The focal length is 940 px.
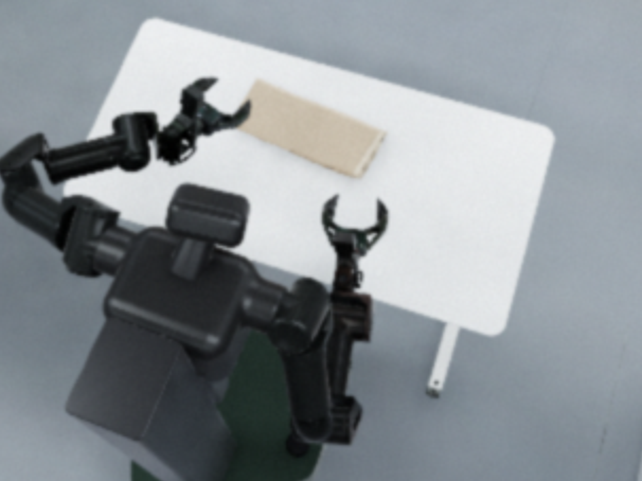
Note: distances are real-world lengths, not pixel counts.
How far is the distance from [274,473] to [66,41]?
187.2 cm

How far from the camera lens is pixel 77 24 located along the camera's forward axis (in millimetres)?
3572

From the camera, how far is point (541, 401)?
3047mm

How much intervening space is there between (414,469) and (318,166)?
1.072m

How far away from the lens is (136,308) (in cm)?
173.5

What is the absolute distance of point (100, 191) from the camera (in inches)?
96.54

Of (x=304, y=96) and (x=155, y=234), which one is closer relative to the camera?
(x=155, y=234)

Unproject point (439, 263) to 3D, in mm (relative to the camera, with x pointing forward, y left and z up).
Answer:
(2379, -297, -57)

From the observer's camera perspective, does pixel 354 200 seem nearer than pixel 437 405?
Yes

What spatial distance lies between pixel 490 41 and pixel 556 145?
48.2cm

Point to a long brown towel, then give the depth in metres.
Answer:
(323, 143), 2.459 metres

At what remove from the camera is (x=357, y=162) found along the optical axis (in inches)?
95.61

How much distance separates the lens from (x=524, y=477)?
9.726ft

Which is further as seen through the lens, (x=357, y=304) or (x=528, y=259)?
(x=528, y=259)

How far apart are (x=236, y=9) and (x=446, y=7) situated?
0.810 metres

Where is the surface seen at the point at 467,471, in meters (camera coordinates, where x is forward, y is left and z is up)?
(2.971, -0.449, -0.709)

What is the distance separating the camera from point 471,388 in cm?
306.2

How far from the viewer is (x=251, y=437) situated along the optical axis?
8.849 feet
